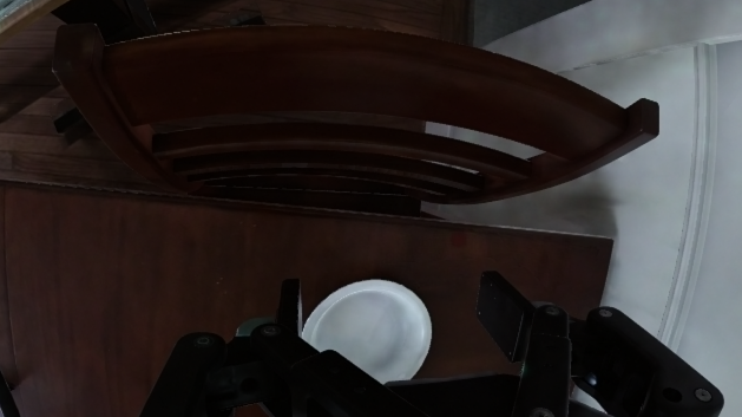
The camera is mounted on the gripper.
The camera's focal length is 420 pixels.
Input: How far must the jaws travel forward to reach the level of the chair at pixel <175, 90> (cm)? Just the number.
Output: 9.3
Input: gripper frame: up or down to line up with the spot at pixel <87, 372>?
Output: down
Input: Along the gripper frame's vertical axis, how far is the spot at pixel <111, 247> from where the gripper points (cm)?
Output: down by 6.1
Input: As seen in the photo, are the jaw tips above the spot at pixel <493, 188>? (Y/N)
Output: N.
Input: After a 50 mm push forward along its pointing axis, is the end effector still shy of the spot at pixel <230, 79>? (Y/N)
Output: Y.
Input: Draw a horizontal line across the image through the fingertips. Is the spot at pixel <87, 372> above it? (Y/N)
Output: N.
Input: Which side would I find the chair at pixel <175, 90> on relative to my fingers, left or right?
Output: left
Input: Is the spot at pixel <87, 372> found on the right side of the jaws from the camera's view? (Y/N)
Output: N.
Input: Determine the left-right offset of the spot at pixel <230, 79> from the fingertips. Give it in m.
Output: left by 0.078
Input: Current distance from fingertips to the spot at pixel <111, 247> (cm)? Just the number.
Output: 32.0
